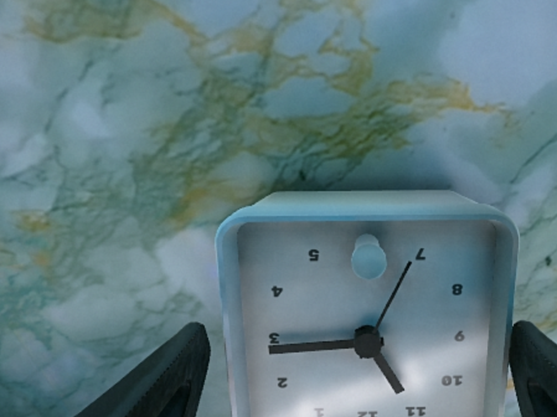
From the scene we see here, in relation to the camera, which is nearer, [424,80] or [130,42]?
[424,80]

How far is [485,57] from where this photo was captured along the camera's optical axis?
106 millimetres

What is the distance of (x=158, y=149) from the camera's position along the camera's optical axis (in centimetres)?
14.0

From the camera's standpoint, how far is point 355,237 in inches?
3.72

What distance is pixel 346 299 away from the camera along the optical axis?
99 millimetres

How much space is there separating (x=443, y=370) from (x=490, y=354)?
1.5cm

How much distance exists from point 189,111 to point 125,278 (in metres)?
0.073

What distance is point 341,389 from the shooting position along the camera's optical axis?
107 millimetres

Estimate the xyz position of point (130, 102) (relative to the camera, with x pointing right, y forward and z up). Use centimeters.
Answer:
(-5.1, 13.8, 3.9)

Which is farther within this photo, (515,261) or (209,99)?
(209,99)

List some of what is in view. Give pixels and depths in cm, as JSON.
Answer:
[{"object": "white square alarm clock", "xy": [340, 354], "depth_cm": 10.4}]

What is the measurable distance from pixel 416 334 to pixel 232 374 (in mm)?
54

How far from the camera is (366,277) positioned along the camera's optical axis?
0.263 ft

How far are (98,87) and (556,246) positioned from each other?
183mm

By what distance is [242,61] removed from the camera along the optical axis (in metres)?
0.126

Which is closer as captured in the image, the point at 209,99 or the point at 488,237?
the point at 488,237

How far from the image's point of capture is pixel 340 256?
0.317 feet

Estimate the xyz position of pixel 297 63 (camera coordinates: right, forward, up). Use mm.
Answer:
(8, 121, 52)
